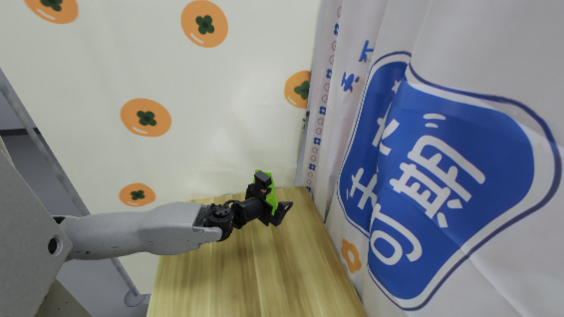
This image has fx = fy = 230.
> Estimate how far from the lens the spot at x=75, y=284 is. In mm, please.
Around 1414 millimetres.
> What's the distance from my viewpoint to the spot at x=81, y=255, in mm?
About 505 millimetres from the camera.
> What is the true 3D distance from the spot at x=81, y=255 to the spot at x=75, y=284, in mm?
Straight line: 1340 millimetres.
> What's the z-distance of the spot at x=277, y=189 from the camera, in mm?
Close to 1084 millimetres.
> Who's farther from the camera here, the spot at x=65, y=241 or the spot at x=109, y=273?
The spot at x=109, y=273 is deeper.
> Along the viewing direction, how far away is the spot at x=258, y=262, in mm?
Roughly 775 millimetres.
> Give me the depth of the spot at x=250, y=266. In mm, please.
The camera is 763 millimetres from the spot at x=250, y=266.
